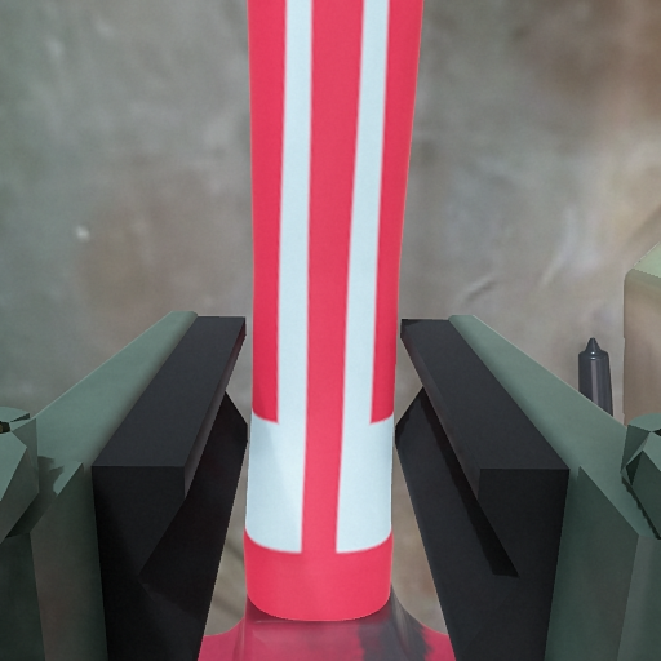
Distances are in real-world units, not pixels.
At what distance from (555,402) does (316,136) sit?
44mm

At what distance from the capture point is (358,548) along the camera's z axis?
0.320 ft

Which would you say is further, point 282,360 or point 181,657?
point 282,360

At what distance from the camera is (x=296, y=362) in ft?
0.294

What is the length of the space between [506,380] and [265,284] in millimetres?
36

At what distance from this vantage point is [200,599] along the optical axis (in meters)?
0.062

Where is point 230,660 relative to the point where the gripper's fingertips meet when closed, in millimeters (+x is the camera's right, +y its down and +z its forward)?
(-17, 50, 12)

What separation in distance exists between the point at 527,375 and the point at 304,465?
0.037 metres

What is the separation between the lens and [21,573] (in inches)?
1.60

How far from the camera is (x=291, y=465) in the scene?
0.094 metres

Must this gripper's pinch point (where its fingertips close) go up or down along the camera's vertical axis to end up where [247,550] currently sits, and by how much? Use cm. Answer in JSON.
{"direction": "down", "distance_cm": 2.6}

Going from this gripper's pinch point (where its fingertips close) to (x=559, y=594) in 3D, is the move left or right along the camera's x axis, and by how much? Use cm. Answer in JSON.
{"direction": "right", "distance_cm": 2.1}

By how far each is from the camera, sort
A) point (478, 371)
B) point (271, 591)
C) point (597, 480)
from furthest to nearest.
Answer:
point (271, 591) > point (478, 371) > point (597, 480)

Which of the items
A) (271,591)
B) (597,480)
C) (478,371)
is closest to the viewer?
(597,480)

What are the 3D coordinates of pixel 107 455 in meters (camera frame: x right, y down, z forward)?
(-0.019, 0.010, 0.053)

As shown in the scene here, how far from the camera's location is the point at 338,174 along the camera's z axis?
8.2 cm

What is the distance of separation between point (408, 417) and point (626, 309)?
86 millimetres

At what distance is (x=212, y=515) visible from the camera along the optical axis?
74 mm

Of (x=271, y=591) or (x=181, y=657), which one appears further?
(x=271, y=591)

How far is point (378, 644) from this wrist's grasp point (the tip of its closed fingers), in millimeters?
43

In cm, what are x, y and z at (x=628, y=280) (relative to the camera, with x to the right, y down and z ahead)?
(7.4, -1.2, 15.6)

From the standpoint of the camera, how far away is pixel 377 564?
9.9 cm

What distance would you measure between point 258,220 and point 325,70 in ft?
0.070

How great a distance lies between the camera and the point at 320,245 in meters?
0.085

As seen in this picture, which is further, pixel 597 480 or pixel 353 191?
pixel 353 191

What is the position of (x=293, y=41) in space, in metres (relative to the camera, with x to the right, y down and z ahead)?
(-0.005, -0.036, 0.078)
